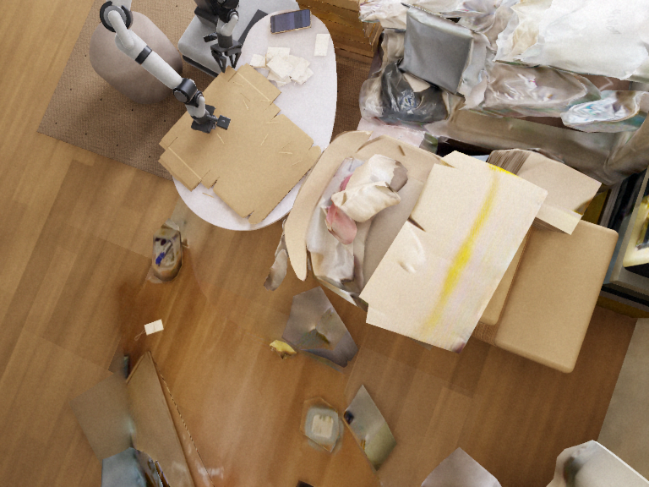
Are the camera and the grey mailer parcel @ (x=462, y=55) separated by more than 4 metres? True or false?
false
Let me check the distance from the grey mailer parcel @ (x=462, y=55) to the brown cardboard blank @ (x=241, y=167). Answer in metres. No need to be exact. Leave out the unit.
0.9
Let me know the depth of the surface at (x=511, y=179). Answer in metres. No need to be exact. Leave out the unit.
1.2
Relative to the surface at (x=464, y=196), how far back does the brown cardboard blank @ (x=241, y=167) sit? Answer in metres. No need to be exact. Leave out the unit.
0.5
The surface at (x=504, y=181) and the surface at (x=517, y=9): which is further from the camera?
surface at (x=517, y=9)
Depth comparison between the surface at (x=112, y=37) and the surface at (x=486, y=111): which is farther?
surface at (x=112, y=37)
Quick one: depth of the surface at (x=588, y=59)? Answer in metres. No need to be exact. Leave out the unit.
1.4
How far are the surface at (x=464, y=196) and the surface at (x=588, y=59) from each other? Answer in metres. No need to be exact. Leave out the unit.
0.6
